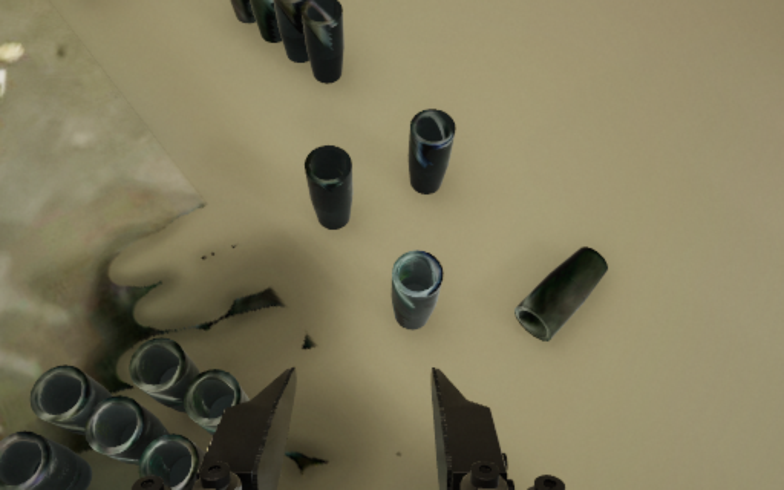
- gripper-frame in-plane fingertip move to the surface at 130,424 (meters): 0.11 left; 0.07 down
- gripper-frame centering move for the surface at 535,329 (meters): 0.08 right; 0.05 down
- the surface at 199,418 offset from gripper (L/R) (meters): 0.07 left
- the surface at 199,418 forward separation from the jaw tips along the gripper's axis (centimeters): 5
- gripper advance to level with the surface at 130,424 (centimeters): 8
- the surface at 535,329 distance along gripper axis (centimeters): 13
